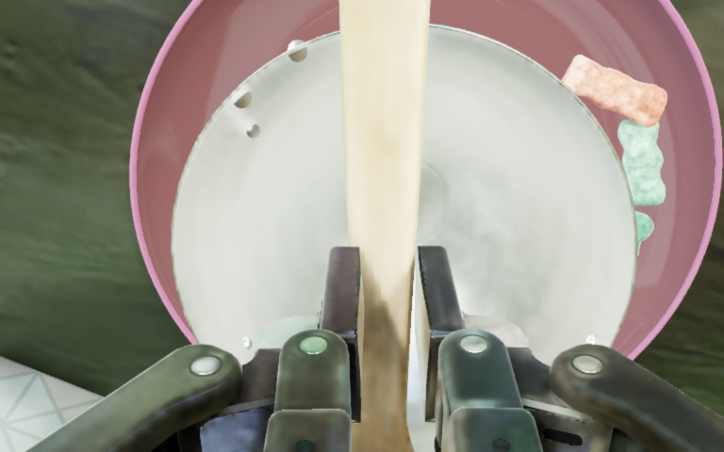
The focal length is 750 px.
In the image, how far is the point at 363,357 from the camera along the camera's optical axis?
178mm

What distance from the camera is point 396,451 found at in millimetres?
181

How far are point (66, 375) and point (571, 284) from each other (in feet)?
0.641

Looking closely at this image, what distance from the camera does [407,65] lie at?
153 mm

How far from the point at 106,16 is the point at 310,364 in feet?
0.526

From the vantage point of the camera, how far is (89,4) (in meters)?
0.236

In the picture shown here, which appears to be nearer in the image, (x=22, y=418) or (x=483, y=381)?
(x=483, y=381)

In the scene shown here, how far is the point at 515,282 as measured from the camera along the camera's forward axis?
0.242 meters

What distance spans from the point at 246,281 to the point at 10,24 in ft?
0.365

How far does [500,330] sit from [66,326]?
0.197m

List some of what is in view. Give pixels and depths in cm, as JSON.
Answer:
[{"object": "small orange candy", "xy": [633, 95], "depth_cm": 22.9}]

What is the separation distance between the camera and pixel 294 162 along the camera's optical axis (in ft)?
0.785

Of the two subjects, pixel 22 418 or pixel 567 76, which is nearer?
pixel 567 76

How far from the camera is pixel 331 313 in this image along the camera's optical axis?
144mm

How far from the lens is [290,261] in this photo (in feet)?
0.811

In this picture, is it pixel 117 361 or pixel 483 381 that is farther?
pixel 117 361

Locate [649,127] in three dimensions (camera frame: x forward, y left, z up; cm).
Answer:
(23.5, -9.0, 3.1)

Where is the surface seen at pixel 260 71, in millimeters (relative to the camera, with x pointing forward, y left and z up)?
(184, 25, 38)
